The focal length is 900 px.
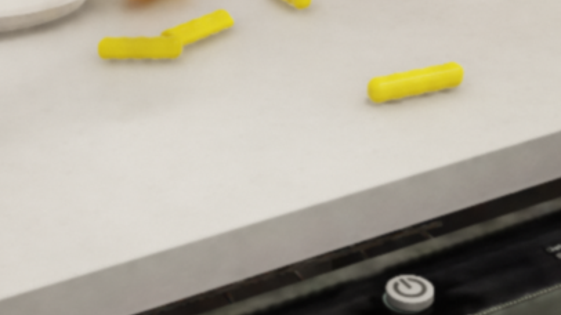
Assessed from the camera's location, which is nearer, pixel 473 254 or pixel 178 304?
pixel 473 254

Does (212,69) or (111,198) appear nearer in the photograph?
(111,198)

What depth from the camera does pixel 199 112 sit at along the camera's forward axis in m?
0.459

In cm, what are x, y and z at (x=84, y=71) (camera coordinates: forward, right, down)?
(51.8, -11.4, -5.0)

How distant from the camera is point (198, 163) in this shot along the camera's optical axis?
0.410m

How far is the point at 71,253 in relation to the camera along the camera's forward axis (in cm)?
34.9

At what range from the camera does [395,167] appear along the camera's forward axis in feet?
1.308

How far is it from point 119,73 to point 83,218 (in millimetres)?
159

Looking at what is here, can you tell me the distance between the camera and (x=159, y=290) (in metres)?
0.356

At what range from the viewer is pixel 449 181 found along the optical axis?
405 mm

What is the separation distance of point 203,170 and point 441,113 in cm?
12.2

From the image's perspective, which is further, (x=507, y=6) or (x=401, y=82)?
(x=507, y=6)

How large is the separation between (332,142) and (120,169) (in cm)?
9.9

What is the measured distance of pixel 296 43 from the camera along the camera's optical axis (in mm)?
539

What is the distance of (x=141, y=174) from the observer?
40.3 centimetres

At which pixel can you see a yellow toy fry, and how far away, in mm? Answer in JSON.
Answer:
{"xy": [219, 22], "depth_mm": 558}

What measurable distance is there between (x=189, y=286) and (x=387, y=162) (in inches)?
4.15

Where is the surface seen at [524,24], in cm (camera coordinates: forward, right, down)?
(54.7, 14.3, -7.9)
